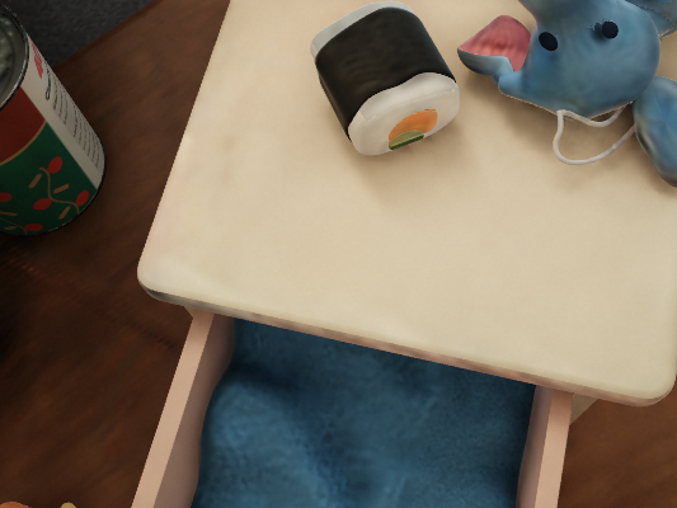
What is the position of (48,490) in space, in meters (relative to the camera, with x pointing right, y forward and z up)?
(-0.110, 0.306, -0.090)

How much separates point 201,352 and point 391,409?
0.06 meters

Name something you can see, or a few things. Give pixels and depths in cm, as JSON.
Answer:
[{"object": "sushi", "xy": [380, 57], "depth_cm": 21.5}, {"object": "blue plush elephant toy", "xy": [581, 52], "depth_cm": 20.9}, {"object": "drawer", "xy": [174, 457], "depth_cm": 22.9}]

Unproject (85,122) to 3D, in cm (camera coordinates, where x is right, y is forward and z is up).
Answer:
(-10.7, 34.0, 5.6)

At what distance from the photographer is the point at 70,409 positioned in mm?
317

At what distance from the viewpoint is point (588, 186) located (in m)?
0.23

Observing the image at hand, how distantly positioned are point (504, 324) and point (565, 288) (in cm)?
1.9

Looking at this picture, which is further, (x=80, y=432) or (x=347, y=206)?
(x=80, y=432)

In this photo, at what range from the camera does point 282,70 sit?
248 mm

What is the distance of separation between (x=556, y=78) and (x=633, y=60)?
0.02 meters

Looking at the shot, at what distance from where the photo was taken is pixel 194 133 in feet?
0.80

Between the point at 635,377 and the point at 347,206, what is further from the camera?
the point at 347,206

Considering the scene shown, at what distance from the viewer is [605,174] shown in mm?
227

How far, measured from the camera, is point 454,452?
0.826 feet

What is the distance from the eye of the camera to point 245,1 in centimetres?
25.9

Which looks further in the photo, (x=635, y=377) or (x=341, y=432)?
(x=341, y=432)

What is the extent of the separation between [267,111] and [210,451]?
0.345ft

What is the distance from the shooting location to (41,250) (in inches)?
13.53
